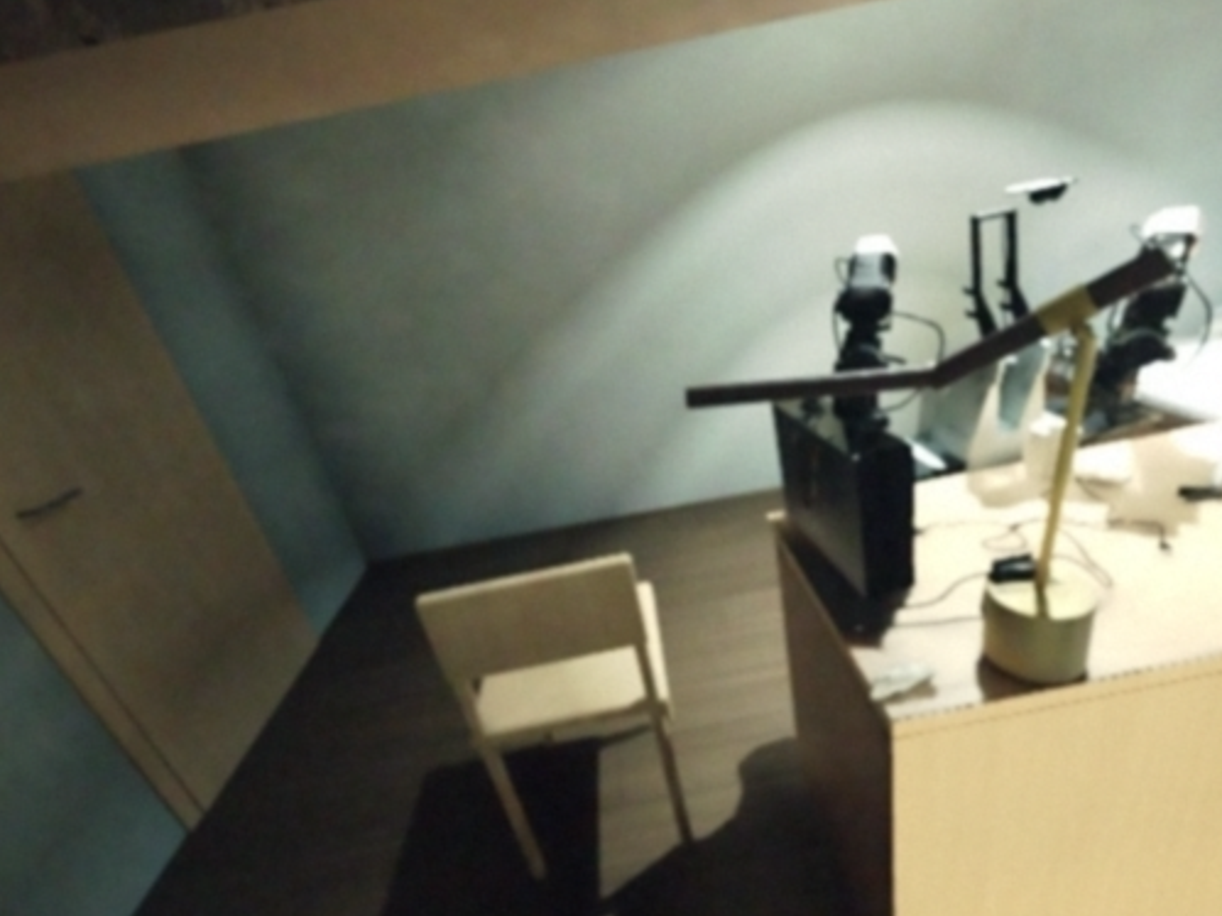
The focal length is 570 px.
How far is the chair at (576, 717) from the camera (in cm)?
116.5
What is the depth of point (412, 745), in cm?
179.2
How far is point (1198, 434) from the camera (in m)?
1.174
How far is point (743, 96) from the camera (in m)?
2.190
